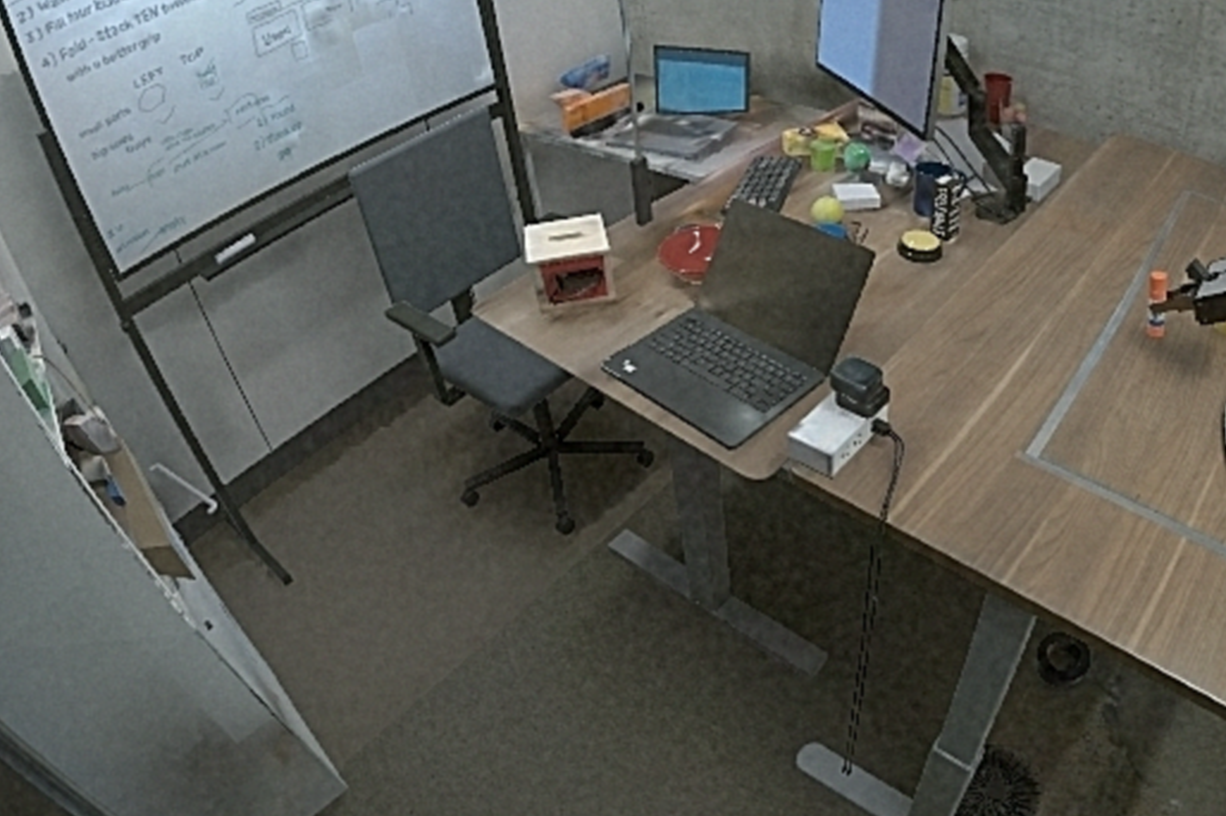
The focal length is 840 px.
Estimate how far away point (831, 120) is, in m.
2.116
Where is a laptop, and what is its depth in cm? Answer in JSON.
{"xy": [738, 351], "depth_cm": 138.0}
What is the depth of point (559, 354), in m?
1.452
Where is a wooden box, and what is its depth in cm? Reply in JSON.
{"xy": [580, 266], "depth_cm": 148.6}
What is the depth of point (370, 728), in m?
1.833
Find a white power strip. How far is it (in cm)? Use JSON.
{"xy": [826, 442], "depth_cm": 107.3}
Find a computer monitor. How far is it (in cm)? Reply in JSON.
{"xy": [898, 58], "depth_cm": 172.5}
